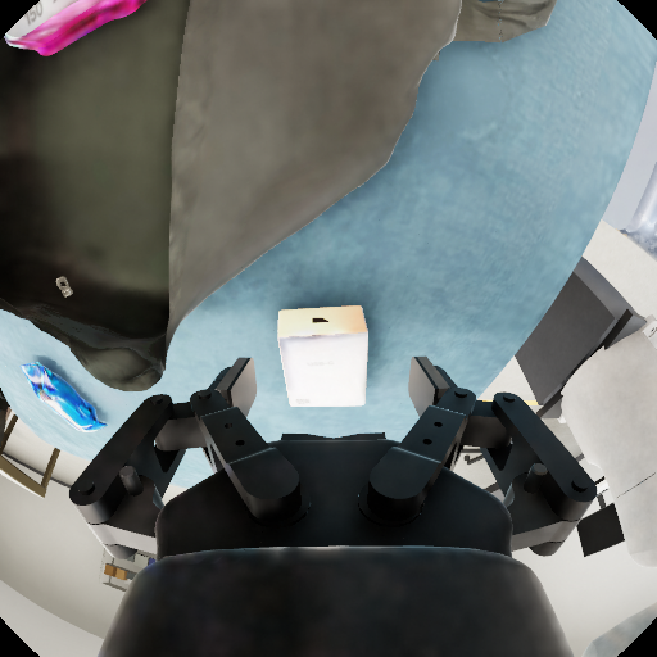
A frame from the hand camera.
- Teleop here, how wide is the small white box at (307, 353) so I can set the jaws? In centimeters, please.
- 5.2 cm
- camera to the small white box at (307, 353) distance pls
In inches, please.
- 7.1 in
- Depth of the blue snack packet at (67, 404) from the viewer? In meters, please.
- 0.239 m
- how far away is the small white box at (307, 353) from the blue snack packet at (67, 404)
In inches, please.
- 11.6 in
